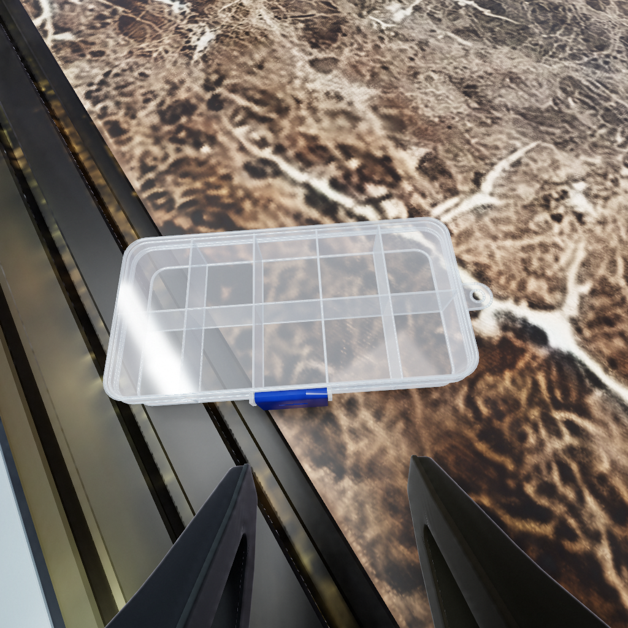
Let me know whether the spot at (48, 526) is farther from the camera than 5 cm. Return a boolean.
True

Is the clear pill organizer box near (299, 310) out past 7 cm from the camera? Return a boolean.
True

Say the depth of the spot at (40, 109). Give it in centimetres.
21.0

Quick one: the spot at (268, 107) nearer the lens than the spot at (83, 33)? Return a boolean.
True

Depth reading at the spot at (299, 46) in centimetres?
22.3

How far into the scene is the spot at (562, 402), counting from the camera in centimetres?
13.7

